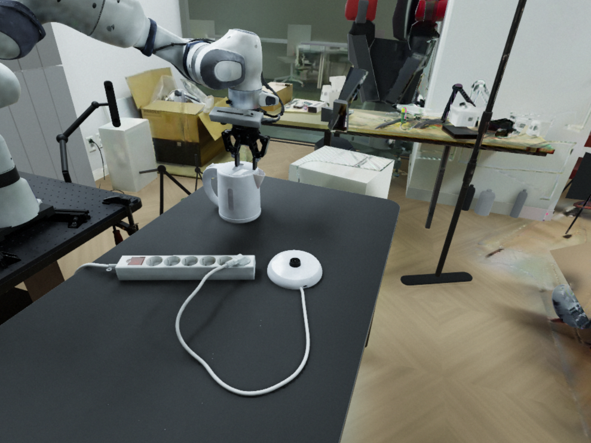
how far away is the white power cord near column 204, row 279 from the camera in this shot

29.4 in

From this vantage point, how far off is the white power strip near column 156, row 265?

32.5 in

What distance separates the white power cord near column 204, row 279 from the white power strip near column 156, row 265?

6.1 in

Tell me the distance from the camera to the surface at column 129, row 316.

29.2 in

Camera distance of the white electric kettle near column 241, row 181?

39.9 in

From the camera's viewpoint, is the surface at column 234, row 264 closer in than the surface at column 238, row 328? Reply YES or NO.

NO

What is the distance between the camera and the surface at column 127, row 270?

32.4 in

Say whether the surface at column 36, row 371 is located less than 57 in from the camera that shot this. Reply YES or NO.

YES

